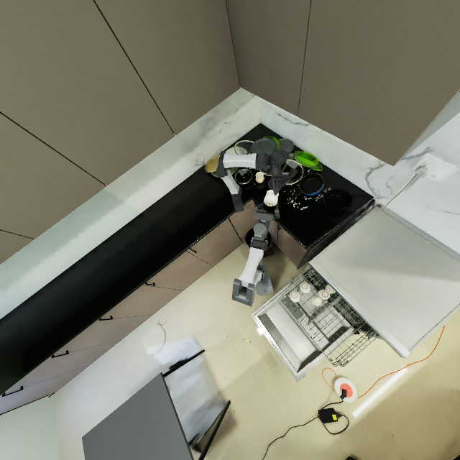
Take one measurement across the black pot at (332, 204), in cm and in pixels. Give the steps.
Physical size ~ 14.9 cm
Edges: (337, 189), (337, 211)
Apparent size = 211 - 189 = 22 px
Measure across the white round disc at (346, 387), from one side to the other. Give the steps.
Physical size ~ 15.7 cm
Edges: (338, 396), (352, 382)
Apparent size = sqrt((352 - 338)**2 + (396 - 382)**2) = 20 px
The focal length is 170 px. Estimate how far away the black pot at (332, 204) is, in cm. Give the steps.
Distance from the camera = focal length * physical size / apparent size = 170 * 14.9 / 22 = 115.1 cm
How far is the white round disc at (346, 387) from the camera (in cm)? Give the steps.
Distance from the camera = focal length * physical size / apparent size = 170 * 15.7 / 20 = 133.4 cm
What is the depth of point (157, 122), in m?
0.825
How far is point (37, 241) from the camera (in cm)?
122.4
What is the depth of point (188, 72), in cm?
76.2
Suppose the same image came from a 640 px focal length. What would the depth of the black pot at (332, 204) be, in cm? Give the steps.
Distance from the camera = focal length * physical size / apparent size = 640 * 14.9 / 22 = 433.5 cm
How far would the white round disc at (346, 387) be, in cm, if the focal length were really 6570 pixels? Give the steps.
Distance from the camera = focal length * physical size / apparent size = 6570 * 15.7 / 20 = 5157.4 cm
